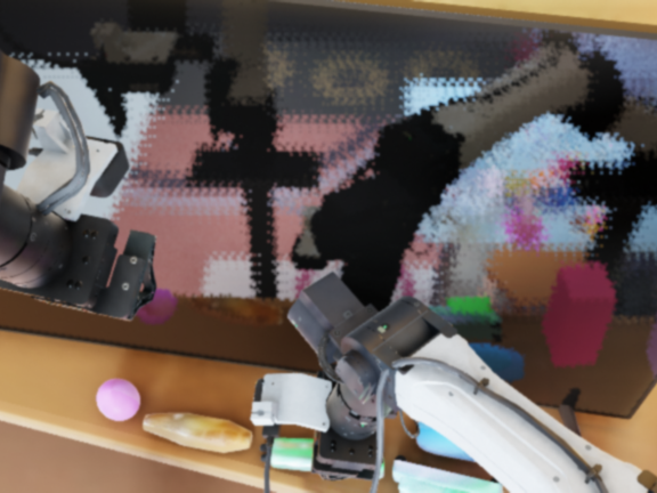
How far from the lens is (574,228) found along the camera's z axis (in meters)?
0.596

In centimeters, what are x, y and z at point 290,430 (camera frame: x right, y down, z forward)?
(-4.6, 22.3, 82.9)

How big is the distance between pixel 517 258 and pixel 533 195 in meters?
0.081

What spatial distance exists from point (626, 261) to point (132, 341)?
0.579 meters

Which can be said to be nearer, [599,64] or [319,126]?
[599,64]

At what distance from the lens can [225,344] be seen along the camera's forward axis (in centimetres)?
83.0

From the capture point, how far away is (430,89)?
1.681 feet

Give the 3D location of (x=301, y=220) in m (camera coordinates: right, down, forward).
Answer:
(-0.025, -0.024, 0.644)

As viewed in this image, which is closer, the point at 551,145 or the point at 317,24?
the point at 317,24

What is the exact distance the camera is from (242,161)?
0.599 m

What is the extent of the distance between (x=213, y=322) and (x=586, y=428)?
471 mm

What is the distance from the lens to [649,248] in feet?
1.964

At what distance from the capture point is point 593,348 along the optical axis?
2.365ft

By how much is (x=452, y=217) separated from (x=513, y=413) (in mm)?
197

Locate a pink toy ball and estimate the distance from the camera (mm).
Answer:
[115, 399], 805 mm

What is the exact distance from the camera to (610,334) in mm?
699

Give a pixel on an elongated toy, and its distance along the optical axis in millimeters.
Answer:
(220, 430), 798 millimeters

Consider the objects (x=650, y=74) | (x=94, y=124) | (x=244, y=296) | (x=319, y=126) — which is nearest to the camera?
(x=650, y=74)

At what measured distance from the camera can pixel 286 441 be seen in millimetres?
784
